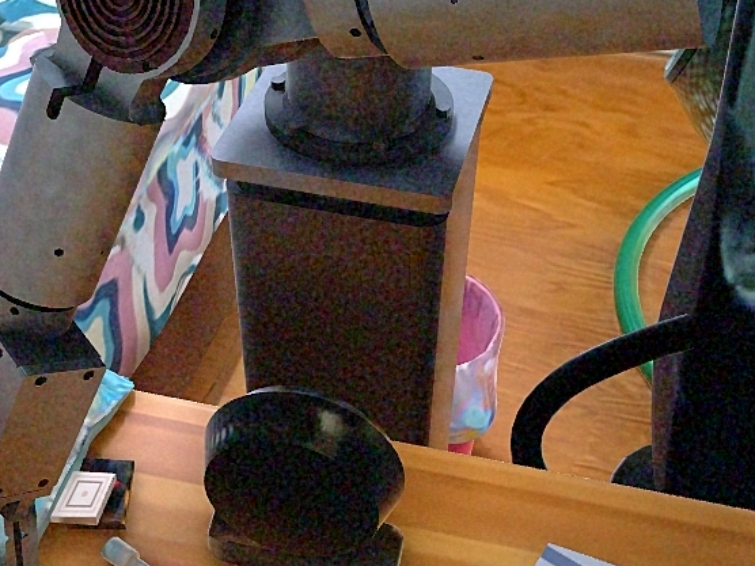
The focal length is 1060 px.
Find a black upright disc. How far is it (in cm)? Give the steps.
Pixel: (312, 508)
Edge pixels: (203, 466), (399, 499)
Apparent size = sqrt((399 - 203)**2 + (499 - 466)**2) = 199 px
Real size ~ 10.5 cm
Depth = focal length * real size / apparent size = 1060 * 10.5 / 199 = 55.9 cm
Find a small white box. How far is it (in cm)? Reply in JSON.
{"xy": [82, 505], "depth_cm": 63.3}
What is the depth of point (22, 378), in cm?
42.4
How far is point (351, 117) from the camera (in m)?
0.71
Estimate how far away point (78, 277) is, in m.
0.43
